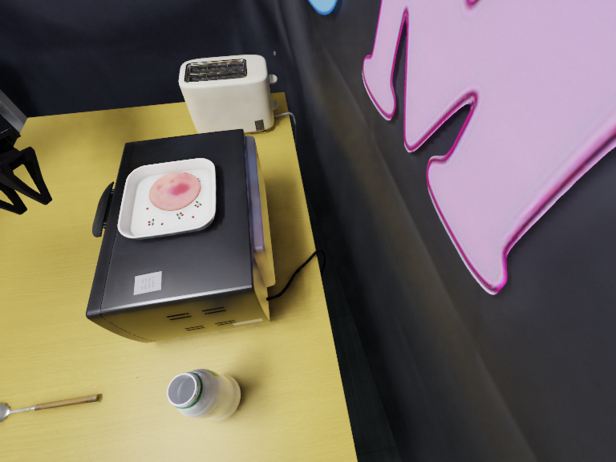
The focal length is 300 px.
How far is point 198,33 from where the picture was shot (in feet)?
3.903

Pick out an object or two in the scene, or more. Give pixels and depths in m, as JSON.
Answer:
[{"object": "wooden-handled spoon", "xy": [5, 409], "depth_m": 0.508}, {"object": "pink ham slice", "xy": [185, 192], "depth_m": 0.499}, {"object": "white square tray", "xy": [149, 224], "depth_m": 0.470}, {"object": "white plastic bottle", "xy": [204, 395], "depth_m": 0.377}, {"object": "white toaster", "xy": [217, 107], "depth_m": 0.779}]

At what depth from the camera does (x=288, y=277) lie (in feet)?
2.095

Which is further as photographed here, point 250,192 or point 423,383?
point 423,383

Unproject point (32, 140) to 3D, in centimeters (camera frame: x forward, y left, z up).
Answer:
(86.2, 79.5, 26.1)

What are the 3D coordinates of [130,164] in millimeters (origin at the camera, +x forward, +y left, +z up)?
(546, 325, 122)

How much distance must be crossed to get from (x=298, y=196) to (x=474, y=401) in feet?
1.755

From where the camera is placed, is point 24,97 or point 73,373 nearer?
point 73,373

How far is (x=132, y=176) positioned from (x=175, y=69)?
1.076 m

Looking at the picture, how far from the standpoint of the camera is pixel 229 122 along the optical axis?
82.0cm

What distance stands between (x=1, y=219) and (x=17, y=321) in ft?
0.960

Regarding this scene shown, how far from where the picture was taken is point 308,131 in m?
1.176

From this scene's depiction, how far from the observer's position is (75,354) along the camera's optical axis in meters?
0.559

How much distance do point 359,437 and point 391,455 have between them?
124mm

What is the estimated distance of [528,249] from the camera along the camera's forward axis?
9.06 inches

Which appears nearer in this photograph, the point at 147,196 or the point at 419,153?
the point at 419,153

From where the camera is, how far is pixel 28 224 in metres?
0.711

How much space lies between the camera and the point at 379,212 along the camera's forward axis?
58.8 centimetres
